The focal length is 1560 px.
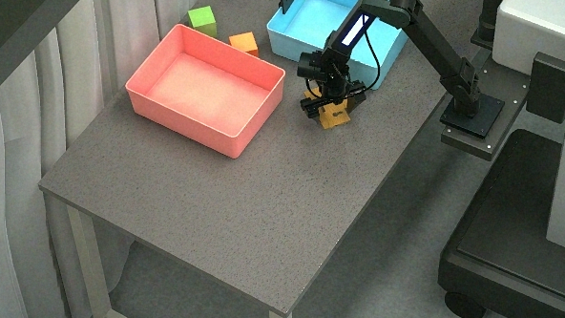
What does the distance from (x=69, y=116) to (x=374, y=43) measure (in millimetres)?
822

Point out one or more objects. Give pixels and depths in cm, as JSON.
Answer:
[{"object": "pink bin", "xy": [234, 103], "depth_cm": 398.4}]

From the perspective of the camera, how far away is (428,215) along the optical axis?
4.69 metres

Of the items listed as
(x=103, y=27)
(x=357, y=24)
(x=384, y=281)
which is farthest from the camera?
(x=384, y=281)

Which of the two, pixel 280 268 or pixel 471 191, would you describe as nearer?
pixel 280 268

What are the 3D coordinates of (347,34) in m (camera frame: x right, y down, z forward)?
(0.152, -0.289, 3.637)

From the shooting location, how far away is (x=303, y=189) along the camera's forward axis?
3.82 meters

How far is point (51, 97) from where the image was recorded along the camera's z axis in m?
3.77

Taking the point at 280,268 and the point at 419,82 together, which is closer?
the point at 280,268

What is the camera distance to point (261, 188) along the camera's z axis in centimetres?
382.8

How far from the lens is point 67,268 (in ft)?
13.97

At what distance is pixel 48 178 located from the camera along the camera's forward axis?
386.6 cm

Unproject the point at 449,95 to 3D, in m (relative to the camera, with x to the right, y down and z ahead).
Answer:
(0.530, -0.203, 4.965)

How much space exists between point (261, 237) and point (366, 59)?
61.1cm

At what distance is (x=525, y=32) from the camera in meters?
3.74

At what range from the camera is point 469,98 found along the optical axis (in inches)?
145.02

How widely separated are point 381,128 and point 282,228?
0.39m

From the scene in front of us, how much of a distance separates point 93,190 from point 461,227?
110.7 cm
